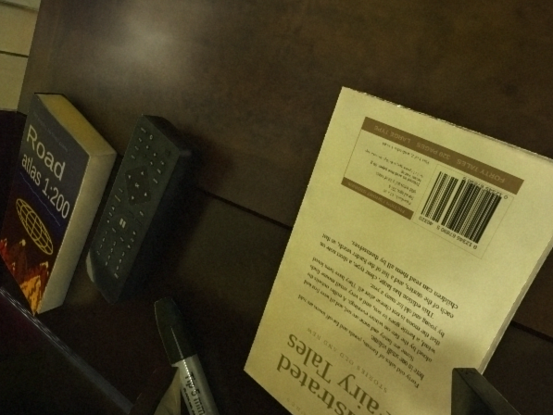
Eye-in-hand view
Operator: Give the depth of the black remote control seen at (x=144, y=195) relative to the camera. Answer in metres. Tell me briefly.
Robot: Roughly 0.361 m from the viewpoint.
Operator: Could you estimate how far the thick book seen at (x=60, y=160) is from the camera, in metres? Tell me briefly.
Robot: 0.424 m.
Operator: Give me the depth of the surface at (x=508, y=285). Answer in metres. Tell me briefly.
Robot: About 0.205 m from the camera.
Operator: If you stretched a string from the black remote control seen at (x=144, y=195) straight to the thick book seen at (x=60, y=160), how long would it be, in metres? Tell me briefly.
Robot: 0.117 m
